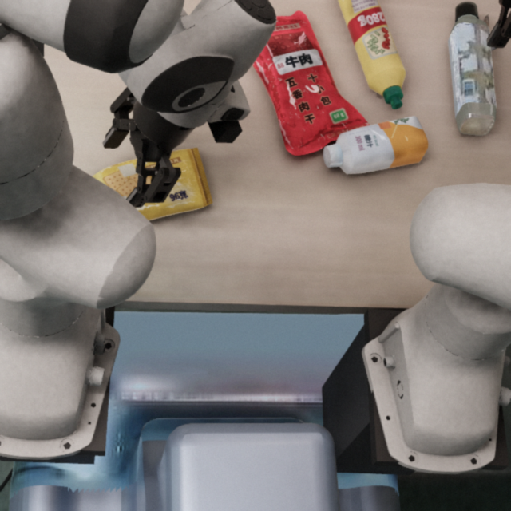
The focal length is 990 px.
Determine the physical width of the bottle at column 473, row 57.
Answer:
It measures about 0.2ft.
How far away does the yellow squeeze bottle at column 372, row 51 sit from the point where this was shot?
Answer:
It's about 4.8ft away.
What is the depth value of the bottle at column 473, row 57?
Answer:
About 4.8ft from the camera.
